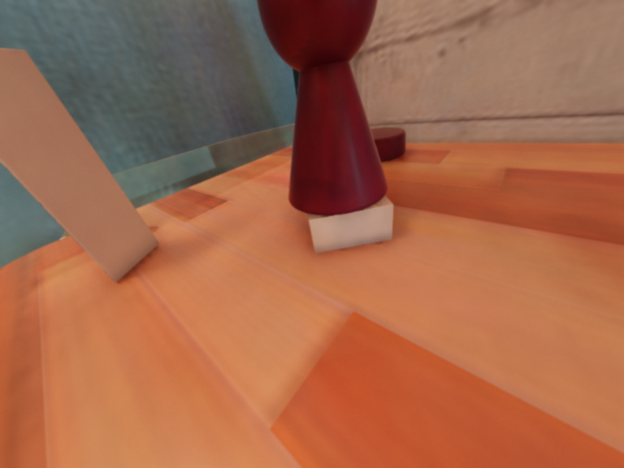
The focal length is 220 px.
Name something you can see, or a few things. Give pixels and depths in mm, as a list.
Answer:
- tall beige block (43, 126): 68 mm
- dark red pawn (340, 131): 64 mm

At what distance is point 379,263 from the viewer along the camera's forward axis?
0.072 m

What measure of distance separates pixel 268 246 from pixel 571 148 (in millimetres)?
175

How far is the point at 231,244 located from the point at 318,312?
0.055 meters

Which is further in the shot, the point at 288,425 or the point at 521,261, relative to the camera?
the point at 521,261

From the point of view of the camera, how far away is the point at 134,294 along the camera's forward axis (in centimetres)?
7.9

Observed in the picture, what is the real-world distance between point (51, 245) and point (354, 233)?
17.2 cm

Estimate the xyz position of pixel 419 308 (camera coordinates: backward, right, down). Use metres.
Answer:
(-0.056, 0.028, 0.019)

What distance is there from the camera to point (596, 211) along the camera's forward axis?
0.249 ft

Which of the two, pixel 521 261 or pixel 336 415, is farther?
pixel 521 261

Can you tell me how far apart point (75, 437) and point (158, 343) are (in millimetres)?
20

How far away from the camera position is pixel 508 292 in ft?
0.184

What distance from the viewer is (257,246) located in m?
0.092

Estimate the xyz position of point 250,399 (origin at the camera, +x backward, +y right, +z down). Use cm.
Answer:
(-4.5, -1.3, 3.4)

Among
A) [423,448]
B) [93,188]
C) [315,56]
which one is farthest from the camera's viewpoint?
[93,188]

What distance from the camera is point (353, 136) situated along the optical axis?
65mm

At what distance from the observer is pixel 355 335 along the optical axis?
5.3 centimetres

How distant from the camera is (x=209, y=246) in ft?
0.320
